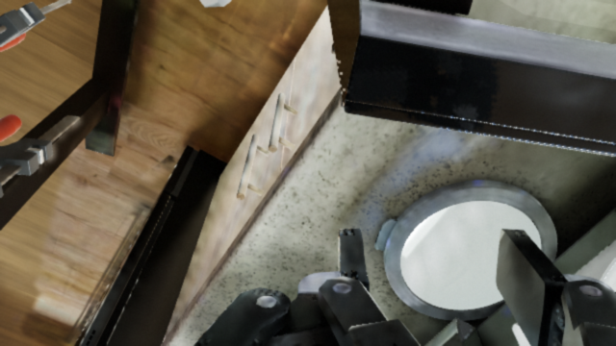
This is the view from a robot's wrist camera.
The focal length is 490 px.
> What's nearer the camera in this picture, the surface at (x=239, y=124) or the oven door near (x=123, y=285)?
The oven door near (x=123, y=285).
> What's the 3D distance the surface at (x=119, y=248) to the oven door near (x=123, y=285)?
~77.4 cm.
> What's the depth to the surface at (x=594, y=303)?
~11.4 cm.
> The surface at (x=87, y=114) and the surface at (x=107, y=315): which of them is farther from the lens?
The surface at (x=87, y=114).
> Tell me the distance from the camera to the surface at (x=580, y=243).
~50.7 cm.
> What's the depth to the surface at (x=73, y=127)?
~101.6 cm.
